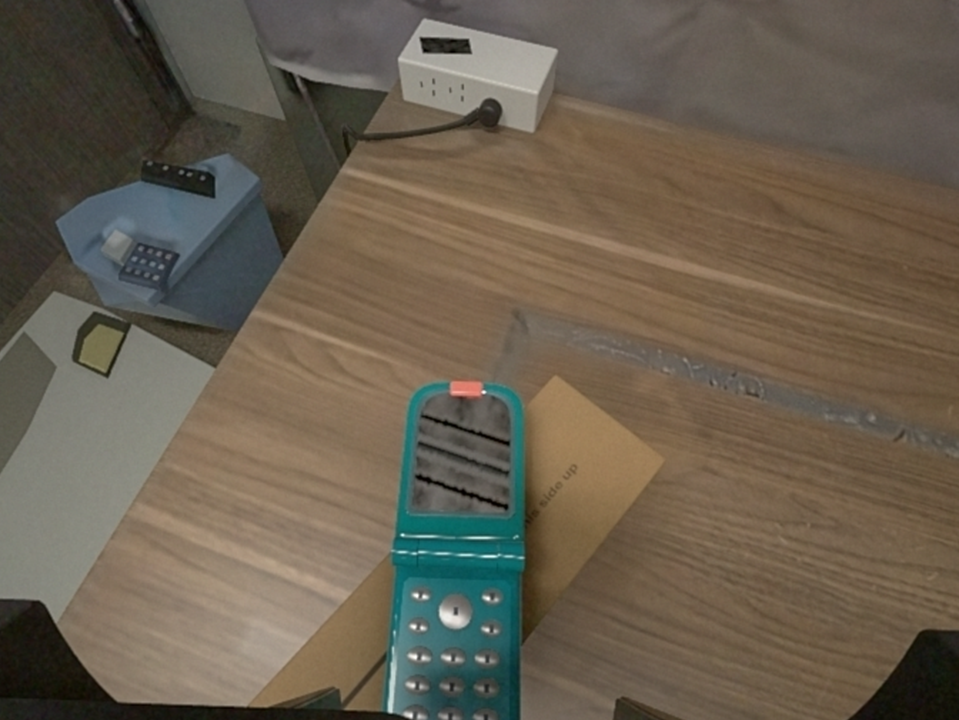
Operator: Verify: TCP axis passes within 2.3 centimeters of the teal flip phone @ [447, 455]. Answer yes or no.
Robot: No
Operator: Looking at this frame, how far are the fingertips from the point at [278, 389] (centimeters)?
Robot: Approx. 32.0 centimeters
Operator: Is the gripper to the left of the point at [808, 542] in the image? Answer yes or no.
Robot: Yes
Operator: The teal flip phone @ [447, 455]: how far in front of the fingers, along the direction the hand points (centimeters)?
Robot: Approx. 8.9 centimeters
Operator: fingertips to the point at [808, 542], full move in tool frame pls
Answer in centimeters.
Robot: 22.3 centimeters to the right / 8.8 centimeters down / 20.5 centimeters forward
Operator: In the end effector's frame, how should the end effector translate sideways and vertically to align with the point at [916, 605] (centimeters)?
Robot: 28.5 centimeters to the right / 11.7 centimeters down
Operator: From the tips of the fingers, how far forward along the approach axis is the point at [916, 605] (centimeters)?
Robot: Approx. 17.8 centimeters
